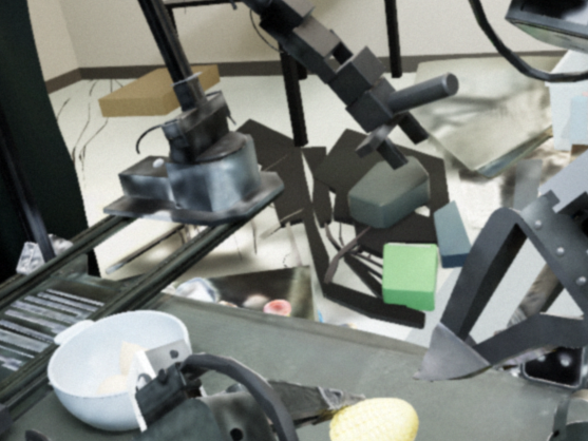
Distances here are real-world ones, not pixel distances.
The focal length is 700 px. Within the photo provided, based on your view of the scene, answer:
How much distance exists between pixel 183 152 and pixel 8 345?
0.300 meters

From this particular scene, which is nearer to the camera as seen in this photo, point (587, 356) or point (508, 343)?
point (508, 343)

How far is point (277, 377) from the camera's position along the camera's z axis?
0.607 meters

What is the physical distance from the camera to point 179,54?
0.863m

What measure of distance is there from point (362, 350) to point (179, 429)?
1.369ft

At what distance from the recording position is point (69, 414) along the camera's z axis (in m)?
0.603

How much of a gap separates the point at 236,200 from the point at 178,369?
677 mm

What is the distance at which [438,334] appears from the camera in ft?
0.914

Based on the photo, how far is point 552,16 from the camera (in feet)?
0.937

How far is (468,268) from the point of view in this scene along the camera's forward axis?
26.2 centimetres

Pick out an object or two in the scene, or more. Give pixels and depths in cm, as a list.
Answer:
- yellow corn [386,420]: 33.2 cm
- grey open cylinder [564,436]: 46.4 cm

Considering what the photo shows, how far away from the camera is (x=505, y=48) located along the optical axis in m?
0.375

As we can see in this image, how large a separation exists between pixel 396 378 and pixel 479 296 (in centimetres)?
33.3

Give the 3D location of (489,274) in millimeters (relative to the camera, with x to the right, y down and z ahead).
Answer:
(71, 20, 260)

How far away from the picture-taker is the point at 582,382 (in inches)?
20.71

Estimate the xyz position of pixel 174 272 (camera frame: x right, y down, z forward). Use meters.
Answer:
(-0.137, 0.060, 0.801)
